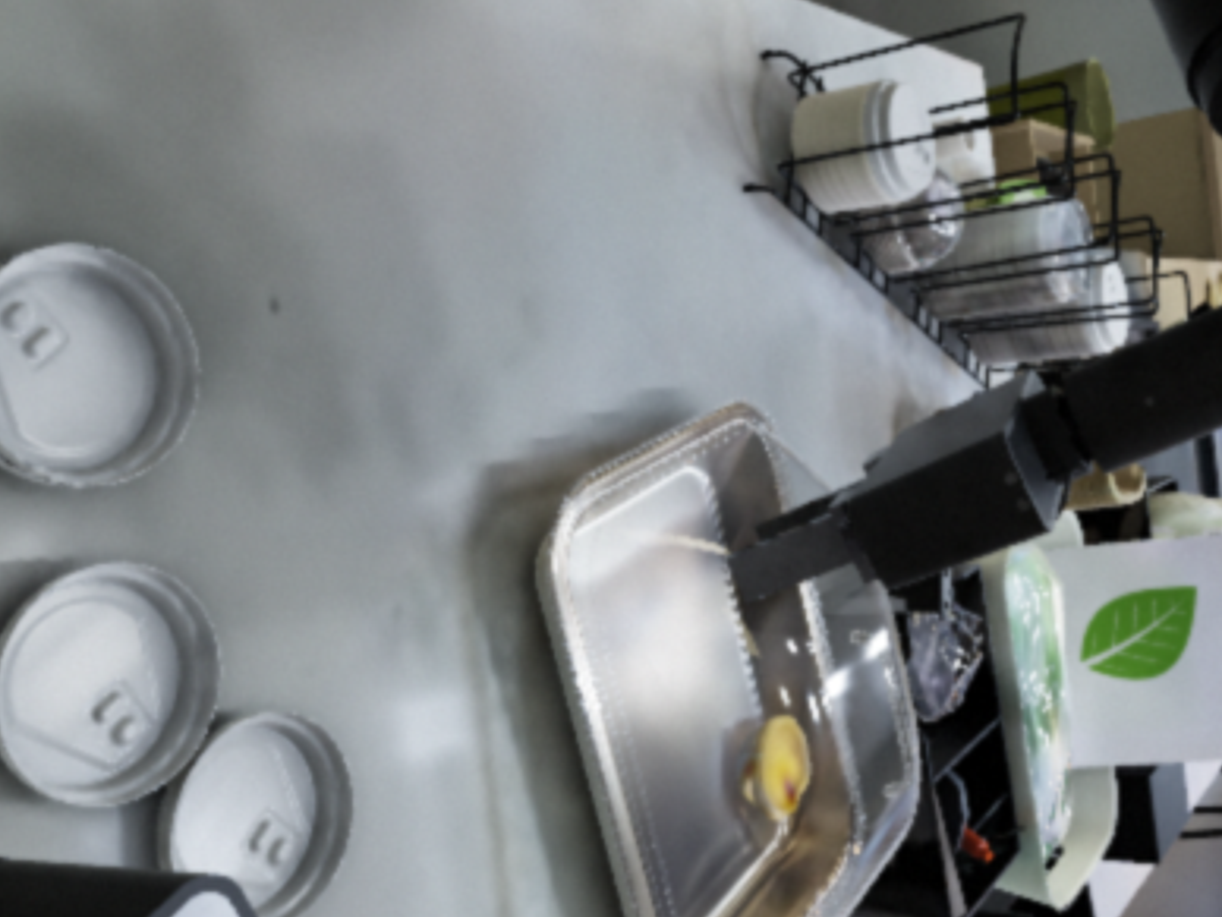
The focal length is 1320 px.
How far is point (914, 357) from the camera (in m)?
1.221
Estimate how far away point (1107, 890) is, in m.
1.555
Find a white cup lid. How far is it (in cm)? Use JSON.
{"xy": [89, 376], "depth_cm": 52.3}
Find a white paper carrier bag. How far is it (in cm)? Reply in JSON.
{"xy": [1166, 650], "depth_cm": 118.8}
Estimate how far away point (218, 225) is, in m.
0.592
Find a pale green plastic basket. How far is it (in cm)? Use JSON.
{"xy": [1103, 789], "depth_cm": 122.9}
